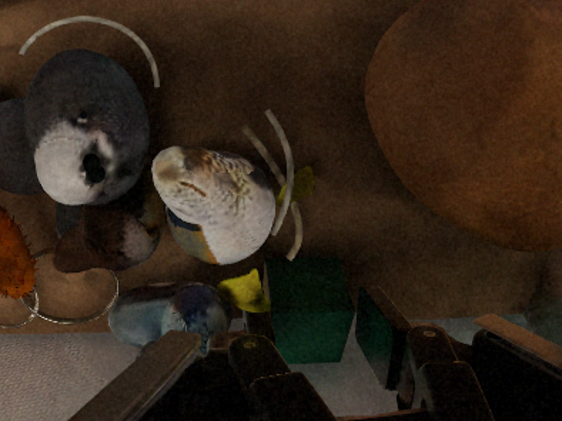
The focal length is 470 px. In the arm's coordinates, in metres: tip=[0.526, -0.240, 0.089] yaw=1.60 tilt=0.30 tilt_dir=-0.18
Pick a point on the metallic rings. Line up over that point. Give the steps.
Metallic rings: pixel (72, 321)
Spot straight below the gripper: (306, 272)
Gap right in the image ~ -0.098 m
Gap up in the image ~ -0.019 m
Image right, in the arm's axes = (cos(yaw), sin(yaw)) = (cos(1.60), sin(1.60)) = (-0.029, 1.000)
Image up, in the arm's axes = (-sin(yaw), cos(yaw)) = (-1.000, -0.029)
Move = gap right * image right + gap up * image up = -0.098 * (-0.029, 1.000) + (-0.019) * (-1.000, -0.029) = (0.022, -0.097) m
Target = tip + move = (0.526, -0.240) + (0.022, -0.097) = (0.548, -0.337) m
Length of the move = sqrt(0.022**2 + (-0.097)**2) = 0.099 m
Lined up already (within 0.02 m)? 0.099 >= 0.02, so no
